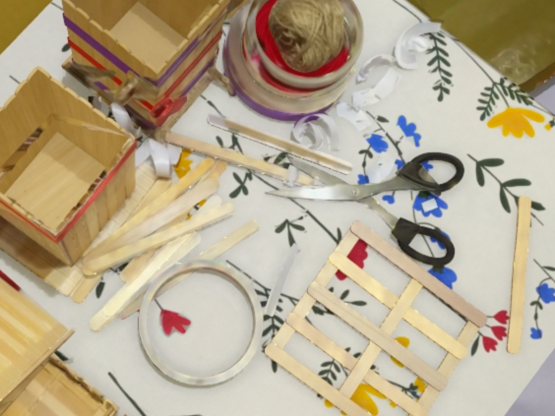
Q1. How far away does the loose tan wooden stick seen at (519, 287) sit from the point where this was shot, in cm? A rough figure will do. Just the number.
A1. 56

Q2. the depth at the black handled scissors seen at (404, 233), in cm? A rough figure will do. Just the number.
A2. 55

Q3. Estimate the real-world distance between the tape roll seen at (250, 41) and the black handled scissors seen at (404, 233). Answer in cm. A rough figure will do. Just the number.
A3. 17

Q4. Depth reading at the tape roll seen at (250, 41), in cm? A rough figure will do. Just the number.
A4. 53

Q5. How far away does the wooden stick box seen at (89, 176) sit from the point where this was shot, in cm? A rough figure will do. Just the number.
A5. 52

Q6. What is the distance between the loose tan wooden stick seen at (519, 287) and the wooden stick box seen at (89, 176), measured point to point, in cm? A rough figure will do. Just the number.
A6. 31

